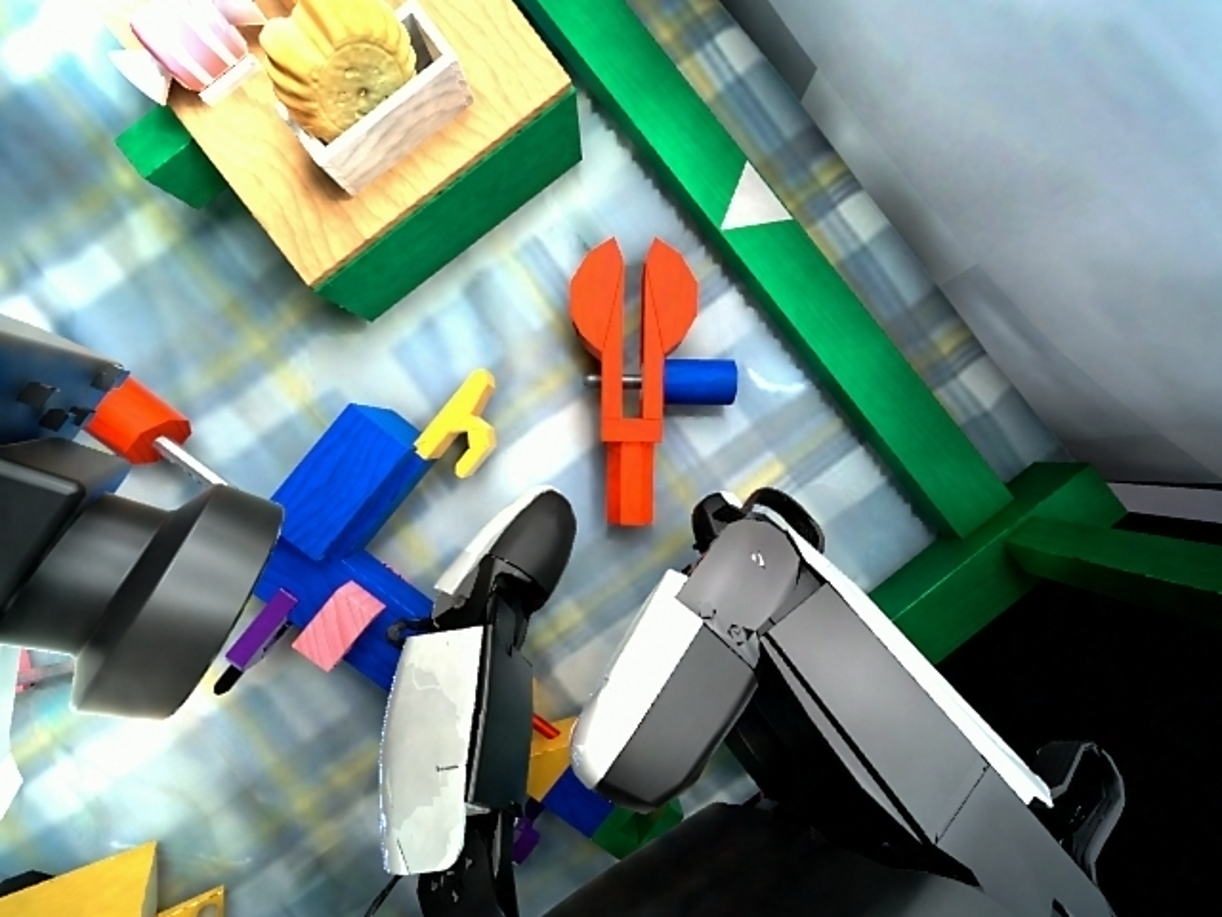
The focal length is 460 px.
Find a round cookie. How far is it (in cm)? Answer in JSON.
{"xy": [342, 81], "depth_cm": 12.8}
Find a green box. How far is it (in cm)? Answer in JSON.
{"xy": [510, 172], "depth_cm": 17.4}
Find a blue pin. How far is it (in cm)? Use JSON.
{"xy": [699, 379], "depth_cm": 18.2}
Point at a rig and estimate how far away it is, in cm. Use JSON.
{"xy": [1053, 528], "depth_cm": 16.6}
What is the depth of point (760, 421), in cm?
20.2
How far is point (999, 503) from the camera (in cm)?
19.0
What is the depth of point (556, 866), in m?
0.206
